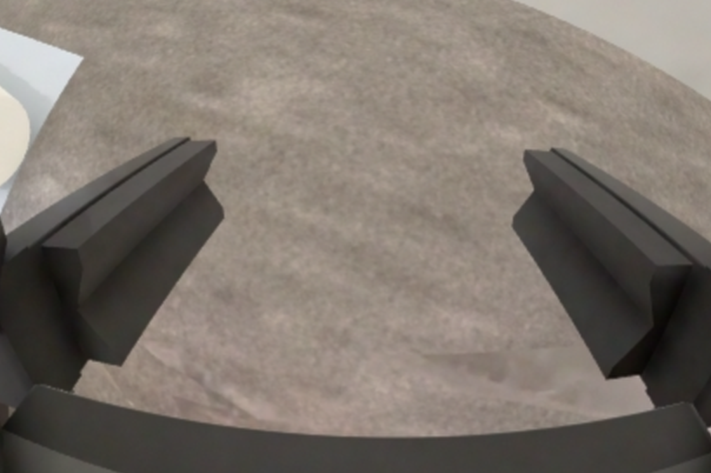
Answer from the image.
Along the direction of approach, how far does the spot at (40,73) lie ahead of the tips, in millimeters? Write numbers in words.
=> two hundred twenty-nine millimetres
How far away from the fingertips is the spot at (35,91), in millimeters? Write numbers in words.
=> four hundred one millimetres
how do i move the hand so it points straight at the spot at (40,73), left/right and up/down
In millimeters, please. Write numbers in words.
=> left three hundred thirty-seven millimetres, up forty-four millimetres
